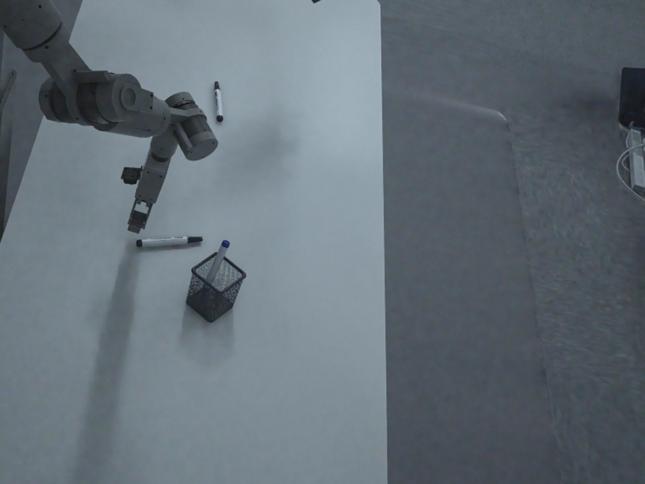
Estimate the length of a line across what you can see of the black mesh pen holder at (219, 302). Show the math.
True size ≈ 11.9 cm
Edge pixels: (194, 310), (232, 262)
Apparent size = sqrt((232 - 194)^2 + (310 - 262)^2) = 61 px
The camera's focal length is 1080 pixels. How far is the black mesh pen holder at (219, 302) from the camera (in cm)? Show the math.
Depth = focal length * true size / apparent size = 1080 * 11.9 / 61 = 210.7 cm
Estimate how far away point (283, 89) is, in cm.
259.7
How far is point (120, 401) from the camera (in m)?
1.869
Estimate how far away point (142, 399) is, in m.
1.883
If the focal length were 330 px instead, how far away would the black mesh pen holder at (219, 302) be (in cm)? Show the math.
Depth = focal length * true size / apparent size = 330 * 11.9 / 61 = 64.4 cm
